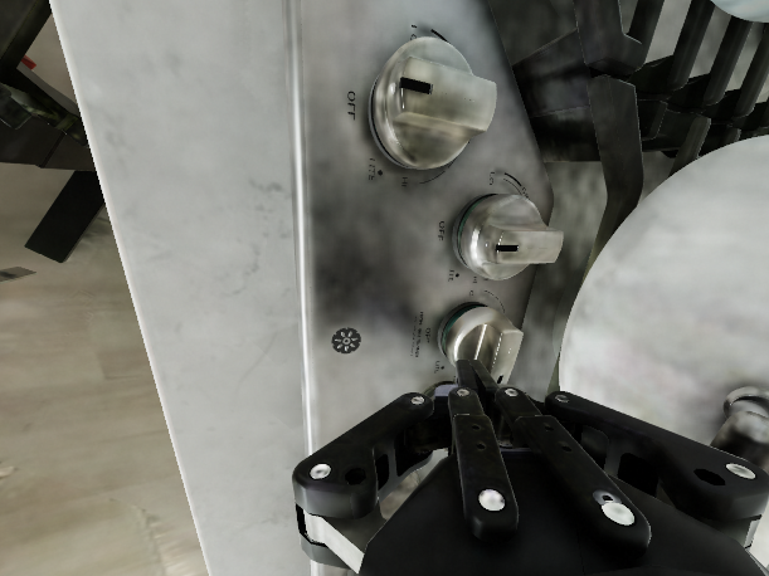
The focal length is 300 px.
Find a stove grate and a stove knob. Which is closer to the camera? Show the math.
Stove grate: pixel (599, 37), depth ~ 12.0 cm
Stove knob: pixel (486, 239), depth ~ 14.2 cm
Depths: 12.0 < 14.2
Closer to the camera: stove grate
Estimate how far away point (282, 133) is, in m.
0.13
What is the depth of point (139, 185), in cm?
11.9
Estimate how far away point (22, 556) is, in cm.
105.6
